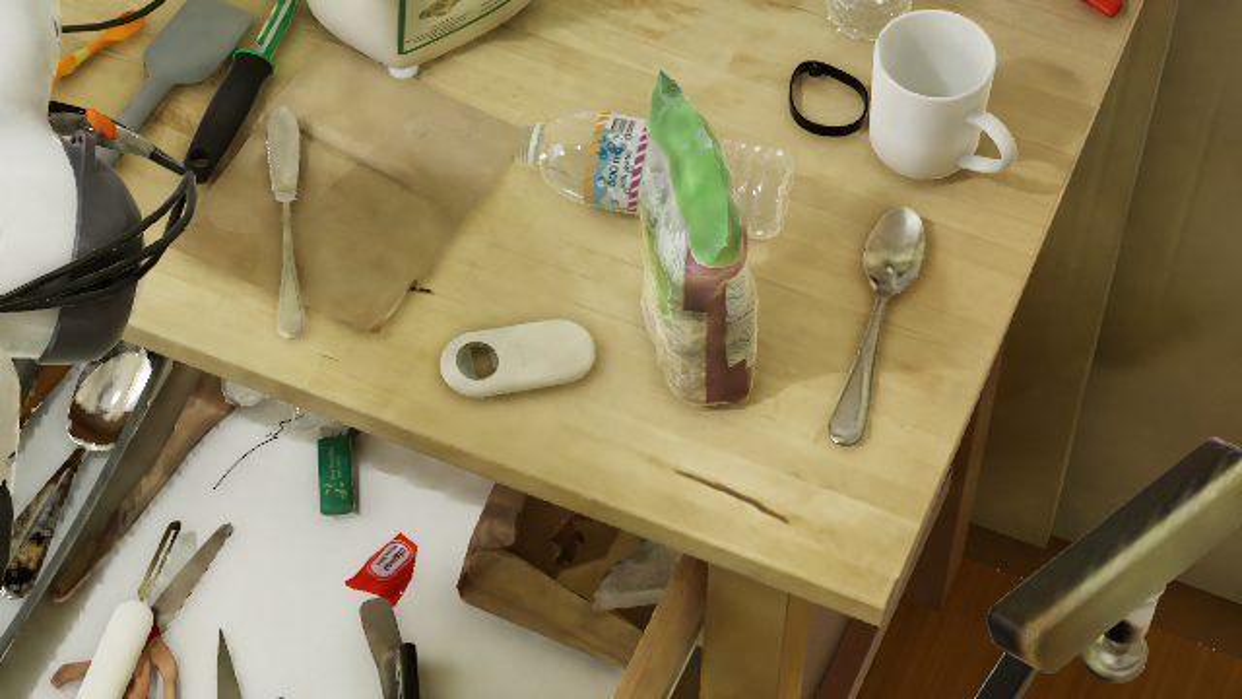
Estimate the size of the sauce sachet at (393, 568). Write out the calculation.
Real span: about 4.8 cm
Edges: (370, 592), (416, 546)
Span in the image = sqrt((416 - 370)^2 + (592 - 546)^2) = 65 px
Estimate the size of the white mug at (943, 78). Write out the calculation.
Real span: about 11.4 cm
Edges: (943, 11), (943, 176)
Span in the image = 176 - 11 = 165 px
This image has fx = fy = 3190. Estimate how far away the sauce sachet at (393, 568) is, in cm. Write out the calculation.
Depth = focal length * real span / span in the image = 3190 * 4.8 / 65 = 235.6 cm
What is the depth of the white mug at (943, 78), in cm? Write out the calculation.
Depth = focal length * real span / span in the image = 3190 * 11.4 / 165 = 220.4 cm
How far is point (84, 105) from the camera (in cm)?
224.9
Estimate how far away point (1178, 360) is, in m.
2.827
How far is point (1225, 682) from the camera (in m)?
3.022
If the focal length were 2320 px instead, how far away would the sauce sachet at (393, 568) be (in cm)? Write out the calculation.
Depth = focal length * real span / span in the image = 2320 * 4.8 / 65 = 171.3 cm
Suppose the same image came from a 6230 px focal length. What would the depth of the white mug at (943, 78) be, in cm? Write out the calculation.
Depth = focal length * real span / span in the image = 6230 * 11.4 / 165 = 430.4 cm
